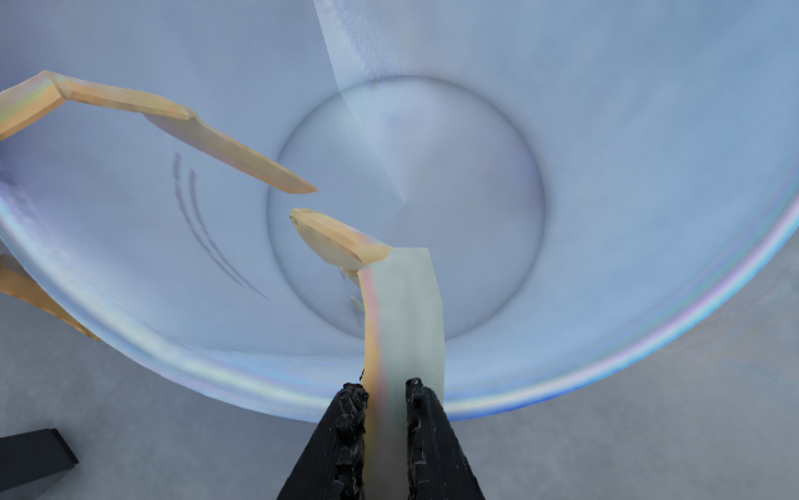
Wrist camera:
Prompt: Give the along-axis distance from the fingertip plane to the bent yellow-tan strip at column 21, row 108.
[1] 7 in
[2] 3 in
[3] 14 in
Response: 2

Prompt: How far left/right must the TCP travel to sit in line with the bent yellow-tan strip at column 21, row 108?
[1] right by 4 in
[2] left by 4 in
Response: 2

